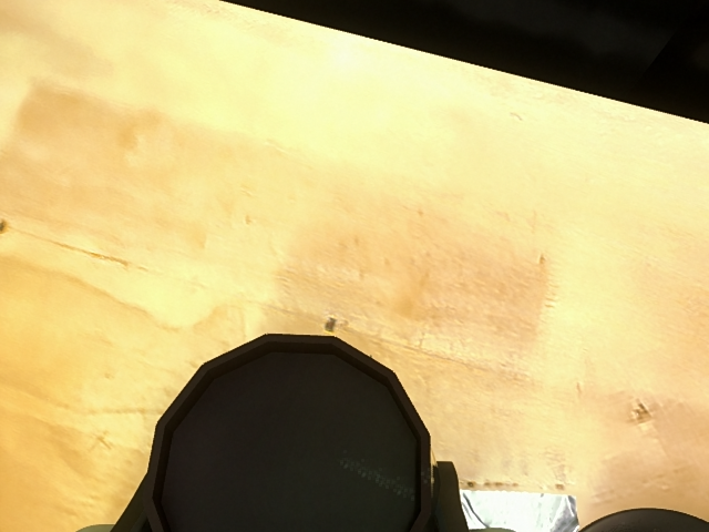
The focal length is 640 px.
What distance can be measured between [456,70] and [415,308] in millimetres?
126

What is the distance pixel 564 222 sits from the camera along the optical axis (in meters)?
0.299

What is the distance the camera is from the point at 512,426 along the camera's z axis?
272 millimetres

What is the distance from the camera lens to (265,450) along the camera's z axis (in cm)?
14.2

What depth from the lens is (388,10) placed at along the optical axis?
0.694 meters

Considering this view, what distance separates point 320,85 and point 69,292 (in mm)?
154

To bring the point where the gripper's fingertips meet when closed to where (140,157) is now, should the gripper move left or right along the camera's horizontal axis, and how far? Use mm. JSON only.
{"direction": "left", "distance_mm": 89}

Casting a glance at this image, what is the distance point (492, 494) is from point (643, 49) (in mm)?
458

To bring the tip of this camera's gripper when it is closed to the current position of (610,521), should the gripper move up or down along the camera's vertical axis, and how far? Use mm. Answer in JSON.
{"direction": "down", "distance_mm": 41}

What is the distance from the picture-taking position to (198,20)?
1.084 feet

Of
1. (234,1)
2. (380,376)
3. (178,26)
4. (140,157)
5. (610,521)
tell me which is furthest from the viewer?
(234,1)

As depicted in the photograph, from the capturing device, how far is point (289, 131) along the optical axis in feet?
1.024

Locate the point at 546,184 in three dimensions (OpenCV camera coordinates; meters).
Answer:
(0.092, -0.039, 0.305)

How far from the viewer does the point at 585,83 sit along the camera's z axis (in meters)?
0.638

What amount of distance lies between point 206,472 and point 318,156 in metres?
0.195

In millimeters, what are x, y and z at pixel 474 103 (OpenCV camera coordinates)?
(60, -80, 317)

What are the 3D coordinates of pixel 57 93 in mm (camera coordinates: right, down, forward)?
(-147, -85, 317)

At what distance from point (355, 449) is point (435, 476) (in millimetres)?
27

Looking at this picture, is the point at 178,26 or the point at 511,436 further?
the point at 178,26

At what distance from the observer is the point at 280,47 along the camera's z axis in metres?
0.326

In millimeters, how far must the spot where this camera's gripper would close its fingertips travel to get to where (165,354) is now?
120

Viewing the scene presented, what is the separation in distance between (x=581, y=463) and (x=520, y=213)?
11.4cm

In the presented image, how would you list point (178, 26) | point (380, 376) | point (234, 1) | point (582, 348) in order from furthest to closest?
1. point (234, 1)
2. point (178, 26)
3. point (582, 348)
4. point (380, 376)

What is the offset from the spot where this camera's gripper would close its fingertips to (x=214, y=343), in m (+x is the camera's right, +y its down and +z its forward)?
(-0.048, -0.028, 0.097)

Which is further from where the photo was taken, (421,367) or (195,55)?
(195,55)

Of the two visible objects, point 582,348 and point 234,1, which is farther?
point 234,1

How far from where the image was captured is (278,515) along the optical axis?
0.135 metres
